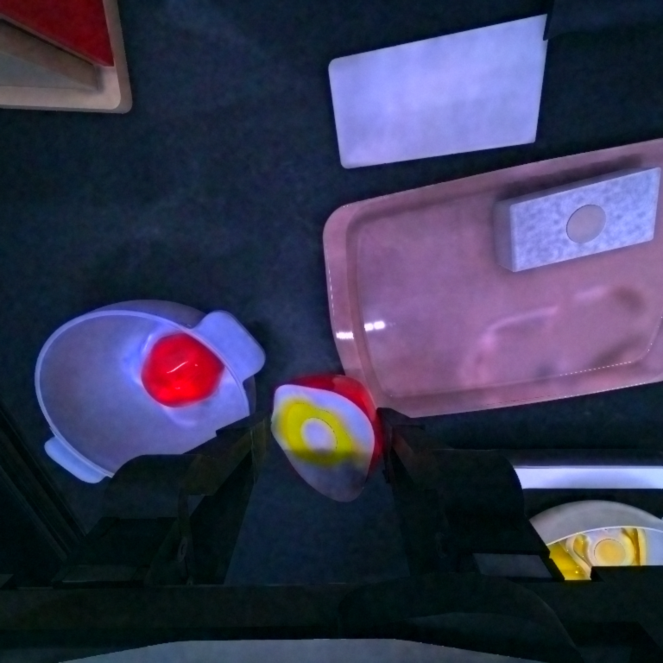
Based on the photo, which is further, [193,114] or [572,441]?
[572,441]

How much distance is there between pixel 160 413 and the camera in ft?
0.807

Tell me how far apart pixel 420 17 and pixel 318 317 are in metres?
0.163

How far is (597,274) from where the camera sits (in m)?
0.206

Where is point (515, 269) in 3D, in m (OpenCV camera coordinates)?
(0.101, -0.034, 0.184)

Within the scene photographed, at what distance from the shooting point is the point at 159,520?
0.269 ft

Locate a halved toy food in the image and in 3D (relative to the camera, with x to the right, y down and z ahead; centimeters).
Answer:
[318, 432], at (-0.6, 4.3, 14.4)

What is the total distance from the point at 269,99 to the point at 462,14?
0.101 m

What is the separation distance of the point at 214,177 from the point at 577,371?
26.7 cm

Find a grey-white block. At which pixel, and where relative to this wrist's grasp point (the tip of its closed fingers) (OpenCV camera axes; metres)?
[618,215], offset (0.149, -0.103, 0.010)

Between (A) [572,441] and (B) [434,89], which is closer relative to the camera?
(B) [434,89]

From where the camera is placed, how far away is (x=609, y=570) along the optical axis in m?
0.068

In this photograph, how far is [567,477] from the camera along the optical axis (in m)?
0.229

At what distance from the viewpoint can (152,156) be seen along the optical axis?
0.189 meters

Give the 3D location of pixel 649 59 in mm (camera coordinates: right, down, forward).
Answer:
(157, -134, 166)

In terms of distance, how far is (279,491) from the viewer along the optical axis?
28.9 cm

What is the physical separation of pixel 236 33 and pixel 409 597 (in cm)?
22.8

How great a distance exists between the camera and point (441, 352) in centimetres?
22.9
